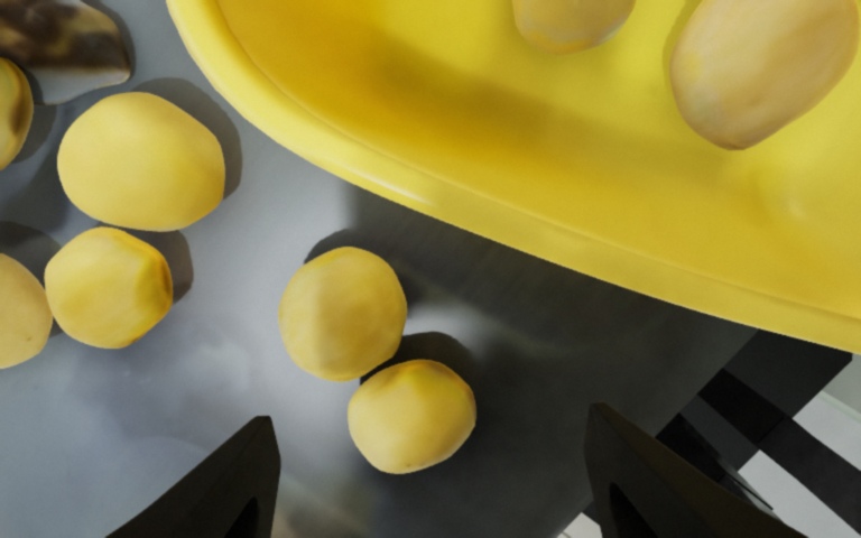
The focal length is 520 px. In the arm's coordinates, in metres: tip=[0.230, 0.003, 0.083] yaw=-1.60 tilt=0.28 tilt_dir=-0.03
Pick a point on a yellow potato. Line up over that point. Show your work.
Yellow potato: pixel (416, 411)
Spot straight below the gripper: (427, 303)
Error right in the picture ~ -0.005 m
Error up in the picture ~ -0.028 m
Picture right, in the arm's axes = (cos(yaw), sin(yaw)) = (cos(-1.60), sin(-1.60)) = (-0.029, -1.000)
Picture up, in the arm's axes = (-sin(yaw), cos(yaw)) = (1.000, -0.029)
Move = error right * picture right + error up * picture up = -0.005 * (-0.029, -1.000) + (-0.028) * (1.000, -0.029) = (-0.028, 0.006) m
Goal = tip + move = (0.230, 0.003) + (-0.028, 0.006) = (0.202, 0.009) m
Distance to move = sqrt((-0.028)**2 + 0.006**2) = 0.029 m
Lined up before the move (within 0.02 m)? 0.029 >= 0.02, so no
